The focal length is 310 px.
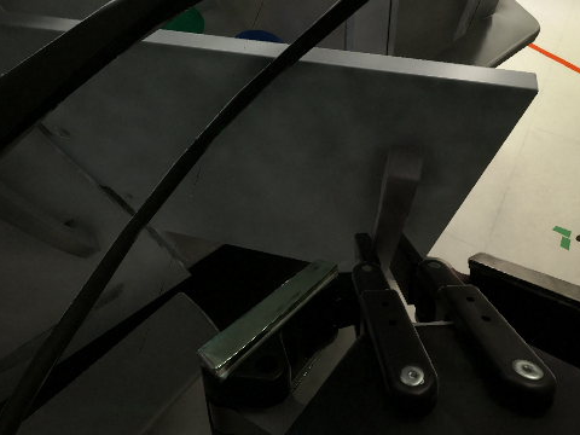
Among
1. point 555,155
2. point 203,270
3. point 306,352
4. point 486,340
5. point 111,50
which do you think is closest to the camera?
point 111,50

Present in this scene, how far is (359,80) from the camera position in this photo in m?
0.102

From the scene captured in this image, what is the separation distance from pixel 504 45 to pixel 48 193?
452 millimetres

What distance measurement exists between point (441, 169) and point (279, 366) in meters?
0.099

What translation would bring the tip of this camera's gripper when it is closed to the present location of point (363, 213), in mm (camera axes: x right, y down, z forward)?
(-7, -19, 7)

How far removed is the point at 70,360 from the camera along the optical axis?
0.413 metres

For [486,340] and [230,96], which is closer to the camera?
[486,340]

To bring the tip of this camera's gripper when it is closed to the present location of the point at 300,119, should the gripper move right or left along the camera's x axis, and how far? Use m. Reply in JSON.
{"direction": "left", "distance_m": 0.044}

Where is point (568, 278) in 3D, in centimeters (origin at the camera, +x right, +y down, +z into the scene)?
(78.4, 17.2, 80.4)

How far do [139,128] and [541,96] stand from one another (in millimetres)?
1557

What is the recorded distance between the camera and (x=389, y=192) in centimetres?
11.9

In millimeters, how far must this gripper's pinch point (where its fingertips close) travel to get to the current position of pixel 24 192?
220

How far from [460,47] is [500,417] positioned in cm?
38.8

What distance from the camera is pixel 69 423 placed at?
192 mm

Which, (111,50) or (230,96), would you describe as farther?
(230,96)

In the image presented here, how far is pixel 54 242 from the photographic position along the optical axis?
0.219 metres

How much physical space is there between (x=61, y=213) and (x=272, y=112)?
192 mm

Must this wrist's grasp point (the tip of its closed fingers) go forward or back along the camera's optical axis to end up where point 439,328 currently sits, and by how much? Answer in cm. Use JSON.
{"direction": "back", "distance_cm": 7.7}

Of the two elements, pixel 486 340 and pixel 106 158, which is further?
pixel 106 158

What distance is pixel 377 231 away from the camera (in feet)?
0.441

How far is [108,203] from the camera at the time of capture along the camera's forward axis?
0.255m

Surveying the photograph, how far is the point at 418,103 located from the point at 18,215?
0.713ft

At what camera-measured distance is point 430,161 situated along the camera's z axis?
0.123 m

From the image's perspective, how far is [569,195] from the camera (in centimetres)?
93.5

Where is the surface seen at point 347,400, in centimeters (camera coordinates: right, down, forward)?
(1.3, 4.2, 7.1)

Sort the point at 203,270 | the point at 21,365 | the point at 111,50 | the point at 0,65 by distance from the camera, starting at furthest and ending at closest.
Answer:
the point at 203,270
the point at 21,365
the point at 0,65
the point at 111,50

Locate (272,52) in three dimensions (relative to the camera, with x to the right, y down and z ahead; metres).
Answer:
(-0.005, -0.056, 0.107)
